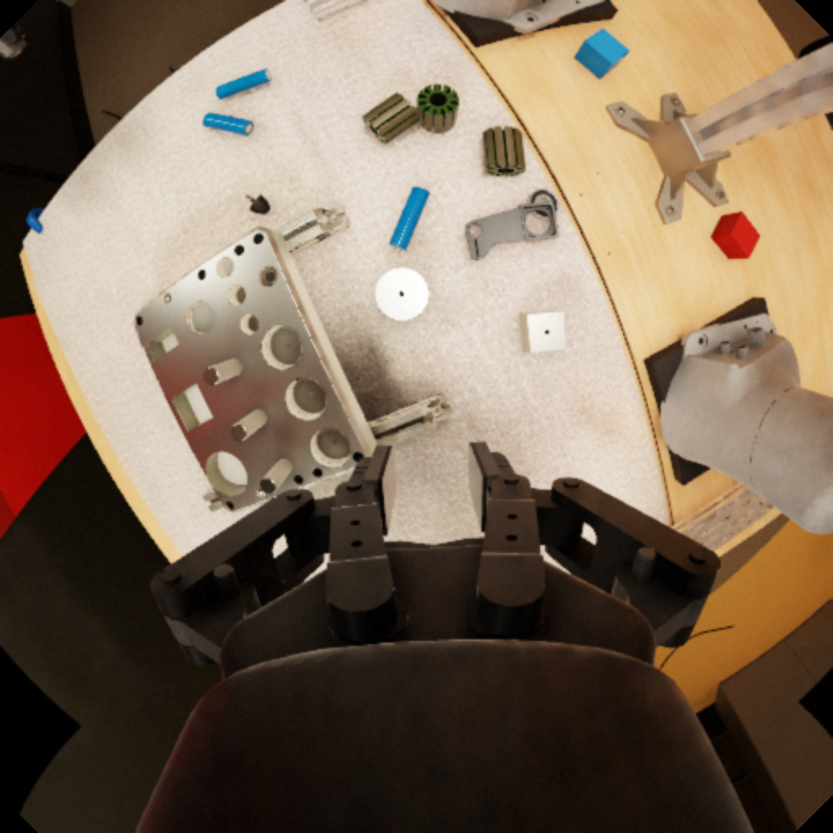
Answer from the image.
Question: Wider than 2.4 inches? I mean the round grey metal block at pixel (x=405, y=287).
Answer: nope

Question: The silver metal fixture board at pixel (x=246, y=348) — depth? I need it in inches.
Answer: 12.8

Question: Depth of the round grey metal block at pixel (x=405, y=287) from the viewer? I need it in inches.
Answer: 13.3

